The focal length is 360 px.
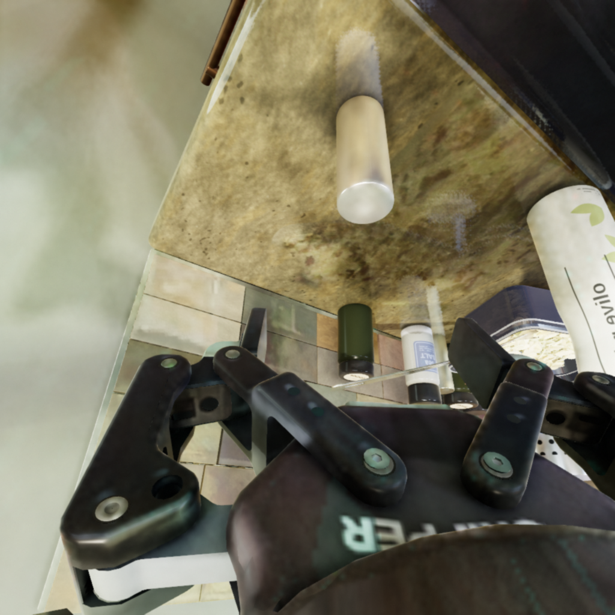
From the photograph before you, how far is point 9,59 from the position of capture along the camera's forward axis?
379 mm

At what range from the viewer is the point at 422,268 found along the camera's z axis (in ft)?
1.26

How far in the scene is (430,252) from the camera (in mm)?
359

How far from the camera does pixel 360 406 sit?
3.89 inches

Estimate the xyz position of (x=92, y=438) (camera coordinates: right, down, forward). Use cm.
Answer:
(-17.0, 10.4, 28.4)

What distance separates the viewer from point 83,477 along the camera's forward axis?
7.0 cm

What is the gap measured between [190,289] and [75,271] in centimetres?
10.4

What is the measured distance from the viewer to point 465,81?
0.22 metres

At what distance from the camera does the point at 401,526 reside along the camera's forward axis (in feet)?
0.22

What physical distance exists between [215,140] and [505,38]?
18.4 cm

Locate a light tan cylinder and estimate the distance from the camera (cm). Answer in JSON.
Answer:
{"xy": [362, 158], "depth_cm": 19.4}

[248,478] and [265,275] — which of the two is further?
[265,275]

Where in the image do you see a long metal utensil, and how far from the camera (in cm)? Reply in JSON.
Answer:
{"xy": [383, 376], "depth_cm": 36.6}

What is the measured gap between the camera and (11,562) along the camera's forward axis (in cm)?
23.9

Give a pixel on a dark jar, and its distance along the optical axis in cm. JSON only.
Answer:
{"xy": [358, 338], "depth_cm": 42.4}

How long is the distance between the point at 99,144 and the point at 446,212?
0.38 m

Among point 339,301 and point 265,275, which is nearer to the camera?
point 265,275

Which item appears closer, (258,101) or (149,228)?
(258,101)

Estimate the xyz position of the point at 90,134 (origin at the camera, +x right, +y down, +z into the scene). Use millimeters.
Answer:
(-241, -192, 398)

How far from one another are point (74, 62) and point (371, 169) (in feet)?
1.46
